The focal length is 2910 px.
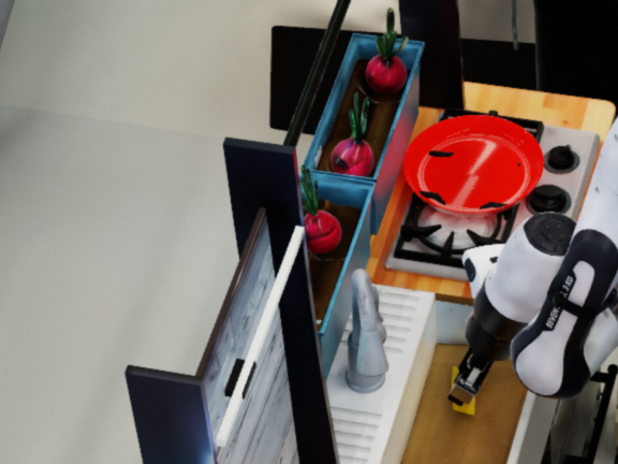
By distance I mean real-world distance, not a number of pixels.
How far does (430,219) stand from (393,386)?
0.271 meters

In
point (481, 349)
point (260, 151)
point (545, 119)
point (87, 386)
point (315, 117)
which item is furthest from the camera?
point (315, 117)

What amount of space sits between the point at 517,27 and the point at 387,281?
126.0 centimetres

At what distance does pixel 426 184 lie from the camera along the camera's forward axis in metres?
3.799

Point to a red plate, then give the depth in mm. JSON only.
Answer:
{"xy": [487, 179], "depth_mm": 3792}

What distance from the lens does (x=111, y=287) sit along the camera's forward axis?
4553mm

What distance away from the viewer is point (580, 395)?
13.444 ft

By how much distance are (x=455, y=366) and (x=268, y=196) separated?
0.585 meters

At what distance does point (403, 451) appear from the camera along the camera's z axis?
3.663 m

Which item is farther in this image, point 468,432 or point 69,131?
point 69,131

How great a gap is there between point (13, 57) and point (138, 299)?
2.046ft

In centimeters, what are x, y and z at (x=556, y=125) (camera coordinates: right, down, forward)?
(33.2, -14.3, 391.0)

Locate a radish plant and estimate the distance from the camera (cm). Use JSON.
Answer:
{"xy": [356, 153], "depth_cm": 366.1}

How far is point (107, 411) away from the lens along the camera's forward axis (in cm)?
437.4

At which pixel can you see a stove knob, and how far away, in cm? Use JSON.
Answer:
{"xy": [542, 202], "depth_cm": 377.0}

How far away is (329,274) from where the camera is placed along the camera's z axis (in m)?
3.552

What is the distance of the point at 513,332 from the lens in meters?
3.477

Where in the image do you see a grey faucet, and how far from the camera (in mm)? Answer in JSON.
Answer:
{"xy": [369, 366], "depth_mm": 3437}

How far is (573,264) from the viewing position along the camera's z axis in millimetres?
3250

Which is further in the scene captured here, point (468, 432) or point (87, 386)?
point (87, 386)

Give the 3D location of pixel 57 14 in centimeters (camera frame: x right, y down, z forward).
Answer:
(-43.3, -37.4, 501.4)
